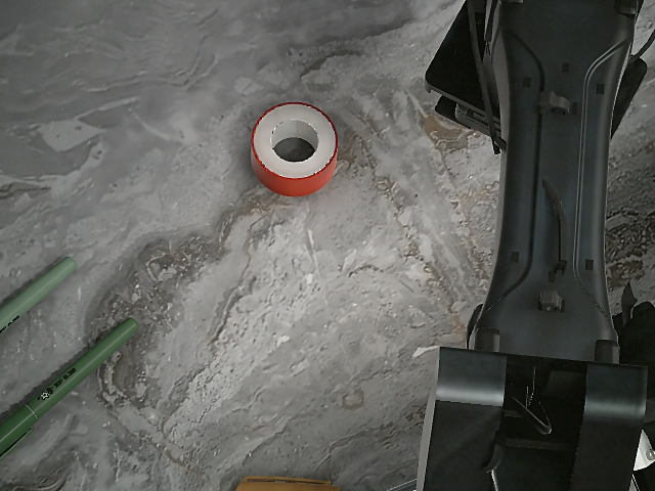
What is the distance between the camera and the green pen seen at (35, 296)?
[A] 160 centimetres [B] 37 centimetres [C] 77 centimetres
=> A
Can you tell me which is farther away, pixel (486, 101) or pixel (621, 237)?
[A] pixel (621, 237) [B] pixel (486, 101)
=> A
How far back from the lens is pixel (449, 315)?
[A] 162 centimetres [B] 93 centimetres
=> A
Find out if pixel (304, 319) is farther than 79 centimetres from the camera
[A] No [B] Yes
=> B
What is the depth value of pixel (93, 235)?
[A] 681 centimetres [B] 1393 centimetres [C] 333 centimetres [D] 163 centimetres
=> D
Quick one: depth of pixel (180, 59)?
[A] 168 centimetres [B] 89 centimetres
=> A
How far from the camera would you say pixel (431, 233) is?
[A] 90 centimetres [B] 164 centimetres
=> B
